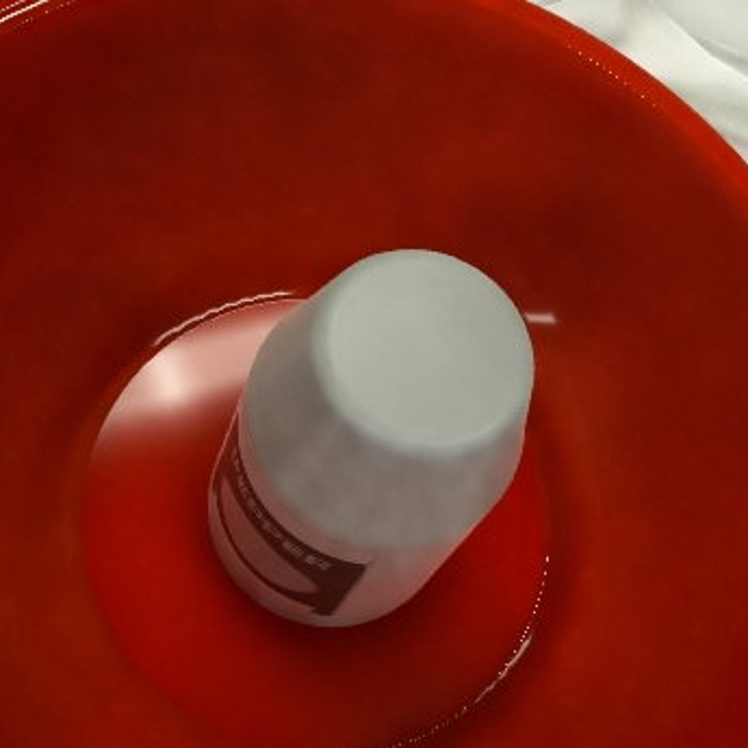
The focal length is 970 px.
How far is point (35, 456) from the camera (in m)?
0.162
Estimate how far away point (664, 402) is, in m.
0.181
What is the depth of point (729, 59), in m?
0.260
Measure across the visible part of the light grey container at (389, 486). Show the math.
Physical span ≈ 3.7 cm
Edges: (263, 342), (472, 528)
Span in the image = √((472 - 263)² + (528 - 342)²) = 280 px
